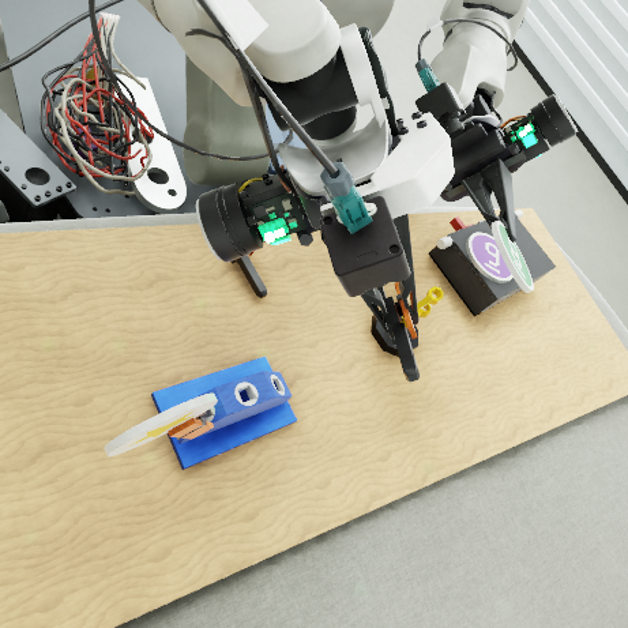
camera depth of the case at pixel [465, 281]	63.1 cm
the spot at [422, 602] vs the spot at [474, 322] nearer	The spot at [422, 602]
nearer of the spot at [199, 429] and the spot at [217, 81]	The spot at [217, 81]
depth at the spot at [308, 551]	43.5 cm
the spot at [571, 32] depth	192.5 cm
